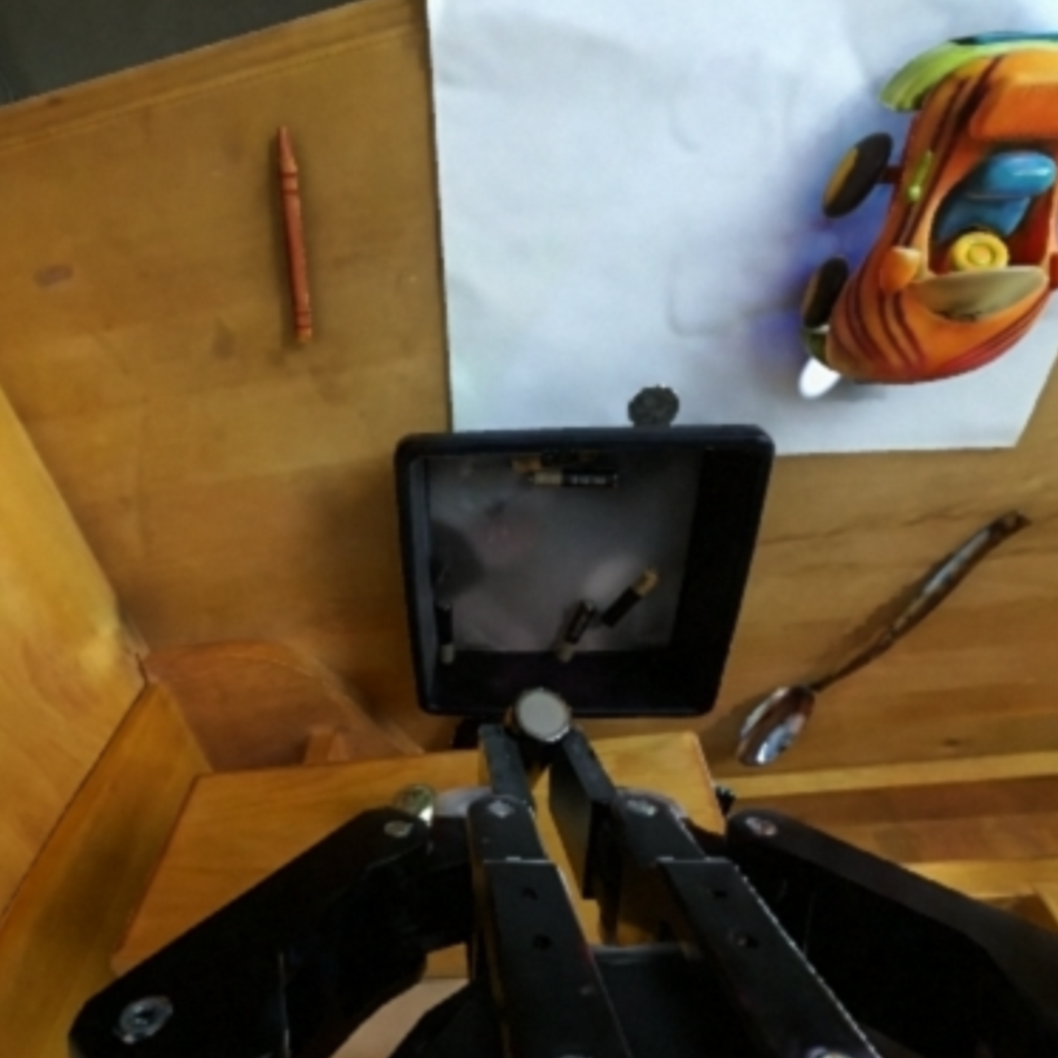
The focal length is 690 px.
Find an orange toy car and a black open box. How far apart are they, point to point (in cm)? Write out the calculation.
Orange toy car: at (954, 244), depth ≈ 26.2 cm
Black open box: at (451, 544), depth ≈ 39.5 cm
Difference across the image ≈ 21.3 cm
Depth difference = 39.5 − 26.2 = 13.3 cm
Straight-line distance = √(difference across the image² + depth difference²) = √(21.3² + 13.3²) = 25.1 cm
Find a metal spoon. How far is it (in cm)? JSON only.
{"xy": [770, 725], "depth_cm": 45.4}
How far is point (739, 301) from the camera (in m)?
0.32
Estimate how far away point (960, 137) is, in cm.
24.0
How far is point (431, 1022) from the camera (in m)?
0.09
